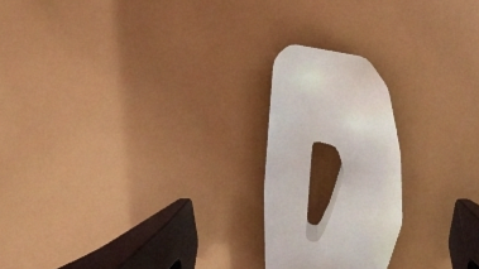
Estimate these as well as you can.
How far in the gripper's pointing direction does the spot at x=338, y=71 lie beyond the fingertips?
Around 21 mm forward.
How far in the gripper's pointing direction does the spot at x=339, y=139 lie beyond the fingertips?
Around 15 mm forward.
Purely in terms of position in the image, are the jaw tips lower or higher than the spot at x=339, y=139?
The jaw tips are lower in the image.
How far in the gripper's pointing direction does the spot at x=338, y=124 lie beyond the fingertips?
Around 16 mm forward.
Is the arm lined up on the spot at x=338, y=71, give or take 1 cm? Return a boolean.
False
